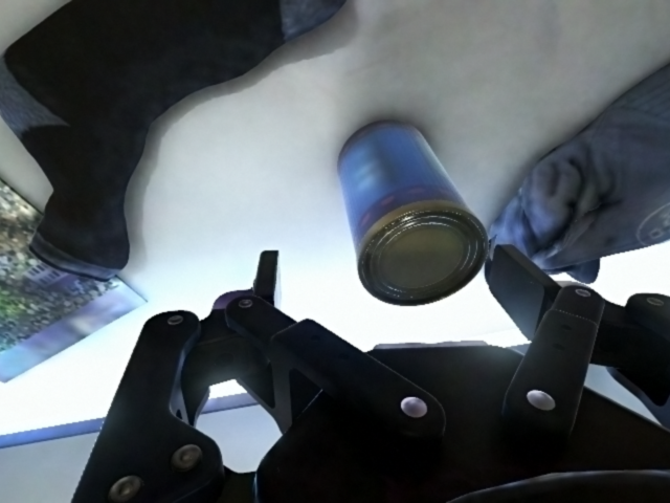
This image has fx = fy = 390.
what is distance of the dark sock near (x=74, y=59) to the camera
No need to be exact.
around 22cm
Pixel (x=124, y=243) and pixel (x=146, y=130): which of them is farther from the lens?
pixel (x=124, y=243)
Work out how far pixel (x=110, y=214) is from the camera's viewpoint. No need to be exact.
around 28cm
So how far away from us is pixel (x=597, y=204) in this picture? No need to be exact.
around 29cm
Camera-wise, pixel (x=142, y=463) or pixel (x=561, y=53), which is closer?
pixel (x=142, y=463)
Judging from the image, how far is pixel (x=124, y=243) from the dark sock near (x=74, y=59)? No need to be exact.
around 14cm
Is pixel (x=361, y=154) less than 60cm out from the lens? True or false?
true
